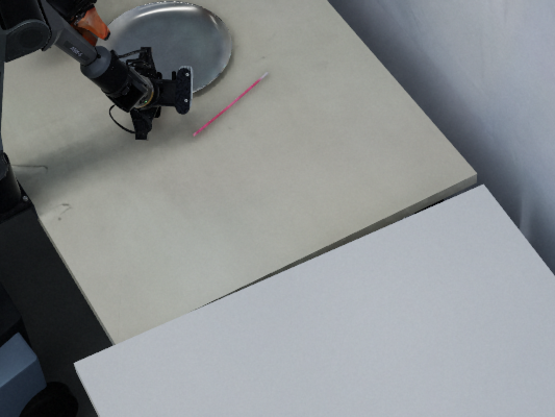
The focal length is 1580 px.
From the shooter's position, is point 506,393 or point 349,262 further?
point 349,262

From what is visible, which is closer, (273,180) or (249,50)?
(273,180)

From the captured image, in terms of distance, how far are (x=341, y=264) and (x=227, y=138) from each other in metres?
0.357

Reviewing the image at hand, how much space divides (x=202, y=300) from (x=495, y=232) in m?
0.503

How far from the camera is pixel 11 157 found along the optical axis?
2.843 m

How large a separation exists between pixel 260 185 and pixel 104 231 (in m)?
0.283

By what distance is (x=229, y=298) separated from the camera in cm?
260.6

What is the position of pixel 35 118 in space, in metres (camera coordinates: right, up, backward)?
(-0.443, 0.165, -2.901)

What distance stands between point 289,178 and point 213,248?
19.6 centimetres

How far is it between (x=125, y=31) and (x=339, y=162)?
532 mm

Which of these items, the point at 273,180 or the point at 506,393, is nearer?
the point at 506,393

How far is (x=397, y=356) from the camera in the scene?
251.4 centimetres

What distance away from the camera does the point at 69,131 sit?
2.874 metres

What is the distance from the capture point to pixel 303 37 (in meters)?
2.987

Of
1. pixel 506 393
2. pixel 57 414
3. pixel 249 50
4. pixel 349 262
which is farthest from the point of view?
pixel 57 414

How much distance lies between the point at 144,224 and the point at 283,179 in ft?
0.841

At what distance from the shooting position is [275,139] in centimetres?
282.9

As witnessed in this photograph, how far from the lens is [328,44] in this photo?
2971 millimetres

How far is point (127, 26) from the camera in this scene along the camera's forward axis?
9.949 ft

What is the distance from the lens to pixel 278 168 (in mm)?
2786

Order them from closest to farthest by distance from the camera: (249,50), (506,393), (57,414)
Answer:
1. (506,393)
2. (249,50)
3. (57,414)

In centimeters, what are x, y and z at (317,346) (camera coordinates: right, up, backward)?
(6.3, -22.1, -253.5)

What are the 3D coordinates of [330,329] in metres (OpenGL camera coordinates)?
(0.086, -0.196, -2.554)
